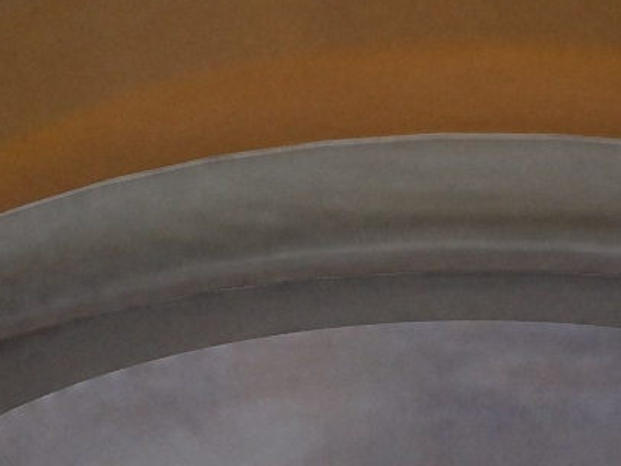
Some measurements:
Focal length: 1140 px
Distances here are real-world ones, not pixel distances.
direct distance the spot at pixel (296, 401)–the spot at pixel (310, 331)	3 mm
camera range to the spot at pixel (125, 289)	25 mm
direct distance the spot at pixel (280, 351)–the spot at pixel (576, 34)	11 mm
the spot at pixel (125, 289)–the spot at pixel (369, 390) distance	8 mm
